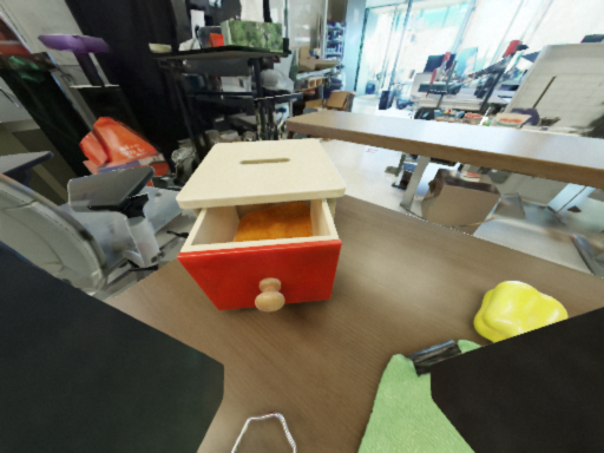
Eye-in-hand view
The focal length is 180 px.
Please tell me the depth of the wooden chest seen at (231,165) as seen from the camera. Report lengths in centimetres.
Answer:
20.1cm
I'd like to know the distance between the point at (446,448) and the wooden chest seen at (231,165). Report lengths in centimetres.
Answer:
28.6cm
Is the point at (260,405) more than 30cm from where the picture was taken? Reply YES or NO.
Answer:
NO
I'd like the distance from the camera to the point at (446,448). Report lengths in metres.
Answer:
0.120m
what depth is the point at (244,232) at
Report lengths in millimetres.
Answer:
209mm
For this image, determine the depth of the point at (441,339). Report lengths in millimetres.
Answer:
171mm
